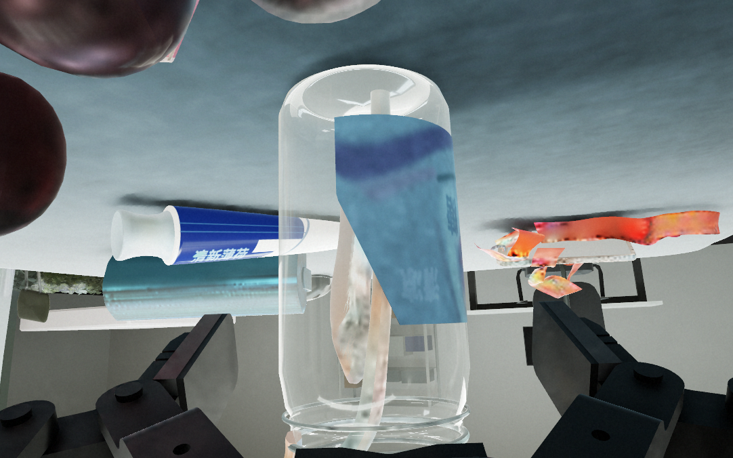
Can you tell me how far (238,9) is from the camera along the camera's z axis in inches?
4.74

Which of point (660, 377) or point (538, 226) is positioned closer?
point (660, 377)

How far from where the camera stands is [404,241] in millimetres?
132

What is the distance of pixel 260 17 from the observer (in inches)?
4.88

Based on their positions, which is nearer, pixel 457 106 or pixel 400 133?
pixel 400 133

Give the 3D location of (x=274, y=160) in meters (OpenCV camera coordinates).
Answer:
(-0.043, -0.032, 0.231)

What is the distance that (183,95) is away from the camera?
16.3 centimetres

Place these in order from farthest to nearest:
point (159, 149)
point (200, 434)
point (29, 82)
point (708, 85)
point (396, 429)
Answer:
point (159, 149), point (708, 85), point (29, 82), point (396, 429), point (200, 434)

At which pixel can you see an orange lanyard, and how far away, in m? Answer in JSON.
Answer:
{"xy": [553, 251], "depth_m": 0.386}

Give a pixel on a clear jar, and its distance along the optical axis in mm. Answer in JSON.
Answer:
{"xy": [350, 254], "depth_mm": 131}

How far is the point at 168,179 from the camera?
25.3 centimetres

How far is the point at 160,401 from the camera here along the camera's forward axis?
96 millimetres

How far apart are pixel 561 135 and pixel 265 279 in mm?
283

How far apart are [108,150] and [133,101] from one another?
54 mm

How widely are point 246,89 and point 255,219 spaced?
0.542ft

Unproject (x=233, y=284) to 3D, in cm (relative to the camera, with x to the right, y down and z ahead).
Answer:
(-11.3, 4.7, 42.6)

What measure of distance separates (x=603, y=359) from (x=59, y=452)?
10.7cm

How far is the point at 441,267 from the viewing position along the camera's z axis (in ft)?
0.448

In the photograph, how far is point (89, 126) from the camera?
0.606 ft
